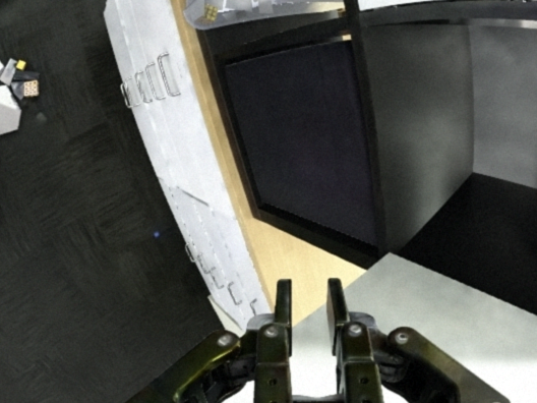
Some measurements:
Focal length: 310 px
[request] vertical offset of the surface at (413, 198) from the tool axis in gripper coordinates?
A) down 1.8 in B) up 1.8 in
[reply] A
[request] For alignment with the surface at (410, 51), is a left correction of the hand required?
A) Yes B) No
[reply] B
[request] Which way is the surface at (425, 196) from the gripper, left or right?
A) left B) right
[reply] B
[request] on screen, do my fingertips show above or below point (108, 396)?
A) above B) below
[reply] A
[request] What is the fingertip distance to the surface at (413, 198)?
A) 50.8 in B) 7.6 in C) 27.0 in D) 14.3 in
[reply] D
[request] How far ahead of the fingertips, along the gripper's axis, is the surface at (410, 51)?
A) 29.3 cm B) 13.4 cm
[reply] A
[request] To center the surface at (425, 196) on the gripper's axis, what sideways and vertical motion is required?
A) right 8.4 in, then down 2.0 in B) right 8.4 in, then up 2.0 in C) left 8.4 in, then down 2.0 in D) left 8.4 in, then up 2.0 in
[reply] A
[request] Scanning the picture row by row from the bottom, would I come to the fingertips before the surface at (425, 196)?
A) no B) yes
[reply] B
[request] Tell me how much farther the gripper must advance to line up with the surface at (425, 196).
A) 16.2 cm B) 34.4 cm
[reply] B
